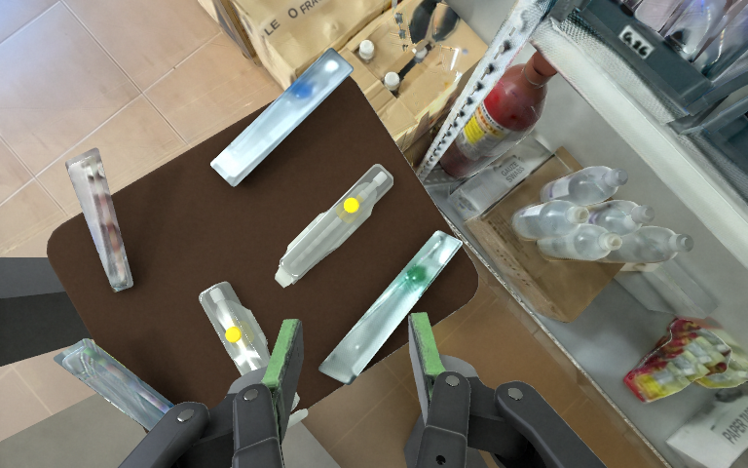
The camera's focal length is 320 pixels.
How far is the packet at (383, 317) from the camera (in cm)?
24.4
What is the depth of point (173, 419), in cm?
9.8
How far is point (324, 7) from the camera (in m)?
0.746
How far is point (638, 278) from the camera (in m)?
0.845
